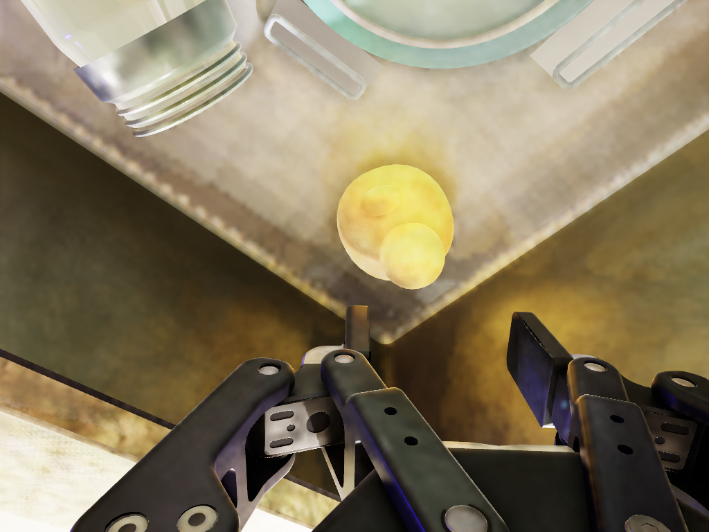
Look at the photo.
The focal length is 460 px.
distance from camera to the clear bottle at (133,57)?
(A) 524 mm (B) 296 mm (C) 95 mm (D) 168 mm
D
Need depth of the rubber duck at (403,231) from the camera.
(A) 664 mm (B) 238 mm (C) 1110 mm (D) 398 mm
B
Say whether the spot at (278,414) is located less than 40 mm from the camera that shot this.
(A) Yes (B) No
B
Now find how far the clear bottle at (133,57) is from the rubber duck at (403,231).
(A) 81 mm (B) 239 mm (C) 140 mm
C
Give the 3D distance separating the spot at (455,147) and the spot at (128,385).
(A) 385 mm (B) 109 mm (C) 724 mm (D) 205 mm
D
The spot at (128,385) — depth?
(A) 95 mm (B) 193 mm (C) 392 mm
B
